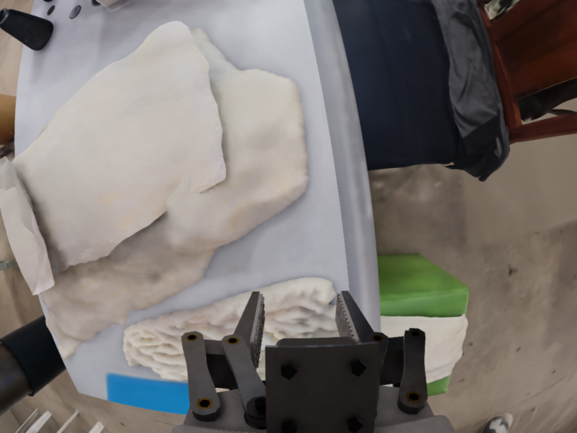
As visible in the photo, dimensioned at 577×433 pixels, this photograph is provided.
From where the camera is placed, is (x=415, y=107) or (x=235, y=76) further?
(x=415, y=107)

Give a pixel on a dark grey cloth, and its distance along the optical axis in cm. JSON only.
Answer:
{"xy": [454, 17], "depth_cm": 45.0}

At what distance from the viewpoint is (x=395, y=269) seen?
88.2 cm

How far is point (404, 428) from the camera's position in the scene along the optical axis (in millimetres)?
64

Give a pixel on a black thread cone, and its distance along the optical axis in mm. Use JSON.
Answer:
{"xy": [39, 28], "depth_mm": 247}

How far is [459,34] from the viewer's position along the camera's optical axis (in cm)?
45.6

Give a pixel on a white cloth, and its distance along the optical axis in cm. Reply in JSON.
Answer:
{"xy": [97, 178], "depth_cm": 22.4}

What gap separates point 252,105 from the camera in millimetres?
251

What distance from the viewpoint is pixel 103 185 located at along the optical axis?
0.734ft

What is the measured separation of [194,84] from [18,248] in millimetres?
316

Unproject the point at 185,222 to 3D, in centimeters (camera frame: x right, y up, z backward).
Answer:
(-8.8, -0.5, -22.8)

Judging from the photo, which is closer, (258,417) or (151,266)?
(258,417)

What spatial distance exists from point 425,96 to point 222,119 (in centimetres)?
48.5

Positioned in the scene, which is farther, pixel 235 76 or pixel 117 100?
pixel 235 76

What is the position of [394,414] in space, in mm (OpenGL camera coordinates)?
(38, -71, -78)

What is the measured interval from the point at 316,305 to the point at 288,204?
10.9 cm

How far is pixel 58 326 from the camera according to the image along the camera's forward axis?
12.78 inches

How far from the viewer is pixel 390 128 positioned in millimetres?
531

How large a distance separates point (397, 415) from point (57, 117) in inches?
15.34

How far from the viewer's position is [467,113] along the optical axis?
0.49 metres
